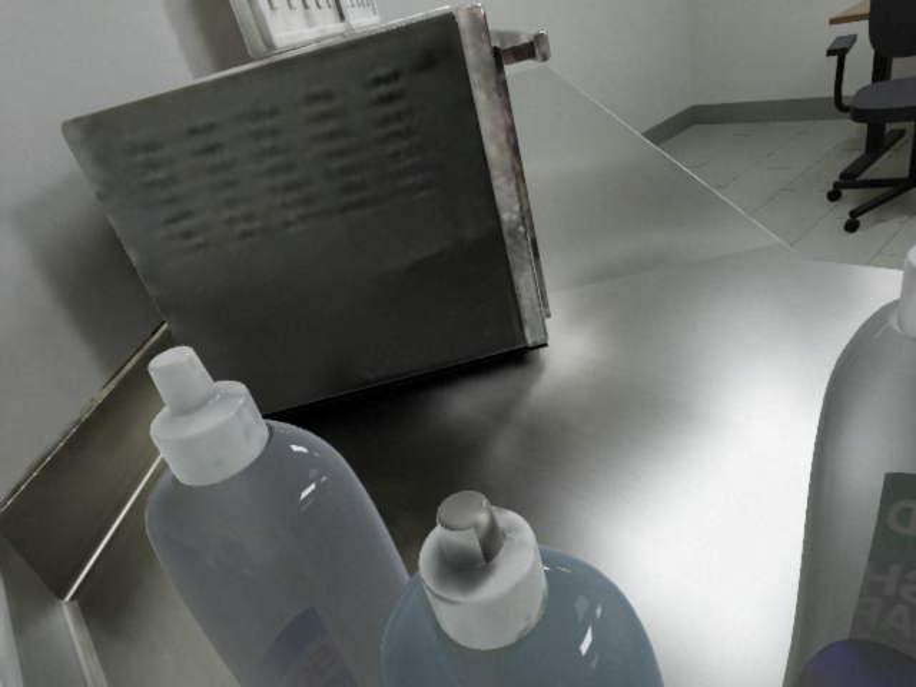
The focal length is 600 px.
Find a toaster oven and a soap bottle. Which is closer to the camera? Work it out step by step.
Toaster oven: pixel (256, 172), depth ≈ 49.7 cm
Soap bottle: pixel (244, 563), depth ≈ 15.9 cm
Comparison: 15.9 < 49.7
Answer: soap bottle
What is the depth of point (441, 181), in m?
0.51
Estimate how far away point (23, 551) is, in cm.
45.1
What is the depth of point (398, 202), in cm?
52.0
